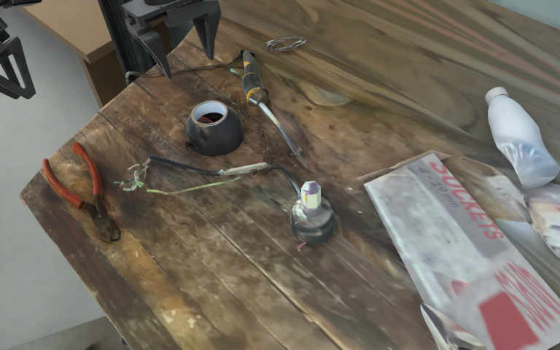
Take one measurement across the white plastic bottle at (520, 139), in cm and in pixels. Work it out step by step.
True size: about 5.5 cm
Opposite edges: (501, 153), (538, 128)
Size in pixels = sqrt((538 - 501)^2 + (153 - 128)^2) = 45 px
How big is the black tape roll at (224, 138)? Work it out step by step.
True size: about 8.3 cm
Opposite edges: (188, 118), (242, 141)
Size in pixels = sqrt((242 - 188)^2 + (141 - 118)^2) = 59 px
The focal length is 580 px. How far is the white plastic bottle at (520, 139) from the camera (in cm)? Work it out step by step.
Depth = focal length * true size / size in pixels = 580 * 5.5 / 45 = 70.9 cm
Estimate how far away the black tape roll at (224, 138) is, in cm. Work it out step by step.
Depth = focal length * true size / size in pixels = 580 * 8.3 / 59 = 81.6 cm
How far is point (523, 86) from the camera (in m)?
0.88
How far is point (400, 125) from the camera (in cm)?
84.7
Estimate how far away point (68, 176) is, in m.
0.83
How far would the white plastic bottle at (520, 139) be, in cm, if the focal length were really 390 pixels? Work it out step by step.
Depth = focal length * true size / size in pixels = 390 * 5.5 / 45 = 47.7 cm
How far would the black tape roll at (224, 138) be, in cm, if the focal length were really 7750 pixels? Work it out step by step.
Depth = focal length * true size / size in pixels = 7750 * 8.3 / 59 = 1090.3 cm
